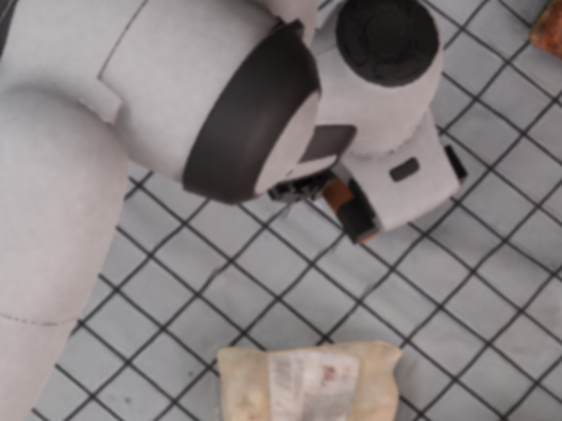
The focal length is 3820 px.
**How far is point x=67, y=90 located from point x=194, y=91? [feet] Answer in a sentence.**
My estimate is 0.2 feet.

**How far is point x=56, y=51 located from point x=134, y=264? [feet] Answer in a sentence.**
My estimate is 2.6 feet.

**How far is point x=548, y=270 located from point x=512, y=327? [feet] Answer in a sentence.**
My estimate is 0.2 feet.

**Report the depth value at point x=194, y=91. [feet] Tell me briefly.**
6.9 feet.

**Given point x=512, y=327 and point x=67, y=90, return the one farther from the camera. Answer in a sentence.**
Point x=512, y=327 is further.

